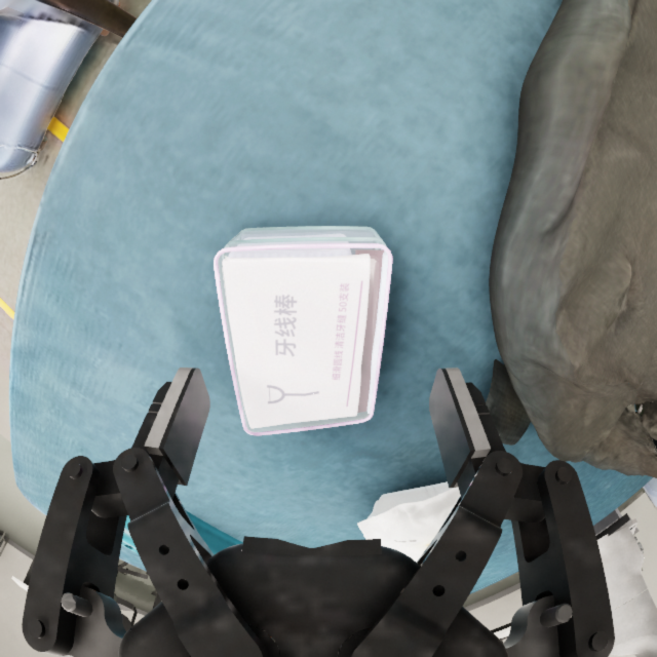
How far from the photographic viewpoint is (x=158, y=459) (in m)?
0.083

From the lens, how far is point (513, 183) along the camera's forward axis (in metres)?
0.106

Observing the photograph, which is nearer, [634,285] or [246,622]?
[246,622]

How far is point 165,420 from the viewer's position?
0.090 meters

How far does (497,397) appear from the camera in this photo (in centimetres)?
17.6

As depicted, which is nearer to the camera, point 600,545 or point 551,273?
point 551,273

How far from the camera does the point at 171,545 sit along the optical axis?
5.4 centimetres

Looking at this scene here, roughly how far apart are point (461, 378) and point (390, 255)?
0.049m

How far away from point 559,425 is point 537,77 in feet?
0.598

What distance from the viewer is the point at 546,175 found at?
0.088 metres

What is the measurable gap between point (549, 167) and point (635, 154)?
2.56 inches

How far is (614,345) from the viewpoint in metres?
0.132

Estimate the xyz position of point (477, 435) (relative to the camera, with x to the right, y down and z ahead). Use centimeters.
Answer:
(4.3, 3.1, 8.6)

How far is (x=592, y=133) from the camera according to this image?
74mm

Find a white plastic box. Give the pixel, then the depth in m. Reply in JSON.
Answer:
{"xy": [307, 275], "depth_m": 0.114}

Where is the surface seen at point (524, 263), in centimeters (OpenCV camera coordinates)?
(7.5, -2.5, 11.0)

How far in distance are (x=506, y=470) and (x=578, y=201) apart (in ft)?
0.323

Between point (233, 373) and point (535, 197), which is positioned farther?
point (233, 373)
